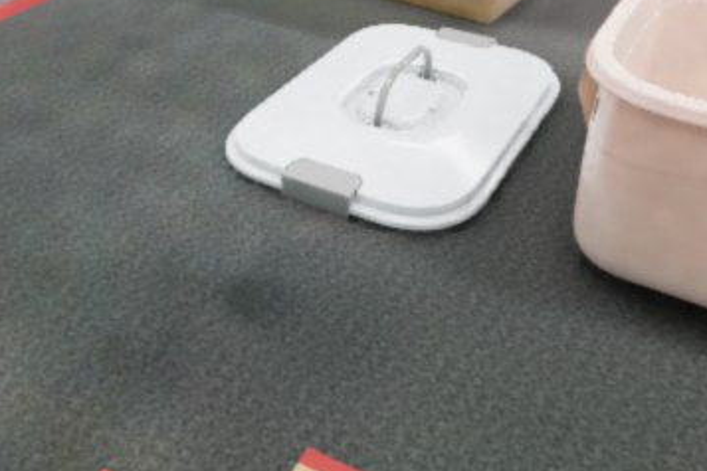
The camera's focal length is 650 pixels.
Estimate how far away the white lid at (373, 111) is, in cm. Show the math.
Actual size ≈ 21.9 cm
Opposite edges: (289, 81), (514, 161)
Size in pixels = sqrt((514 - 289)^2 + (161 - 81)^2) = 239 px
Distance = focal length * actual size / size in pixels = 650 * 21.9 / 239 = 59.6 cm
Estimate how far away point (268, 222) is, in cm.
49.0
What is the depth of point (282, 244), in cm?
47.2
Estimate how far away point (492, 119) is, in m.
0.552
